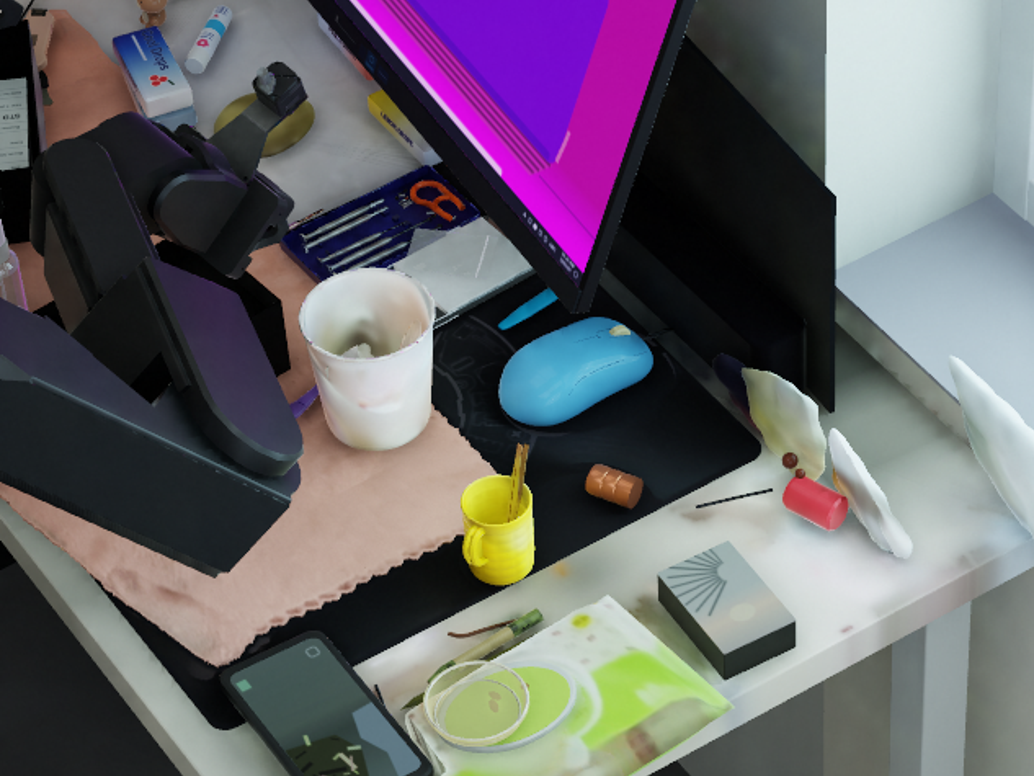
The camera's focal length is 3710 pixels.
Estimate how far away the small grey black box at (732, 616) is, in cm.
258.8
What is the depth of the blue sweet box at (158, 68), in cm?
289.4
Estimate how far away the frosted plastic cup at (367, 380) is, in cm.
258.9
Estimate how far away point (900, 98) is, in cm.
259.1
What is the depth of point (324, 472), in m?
2.575
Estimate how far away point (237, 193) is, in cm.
248.4
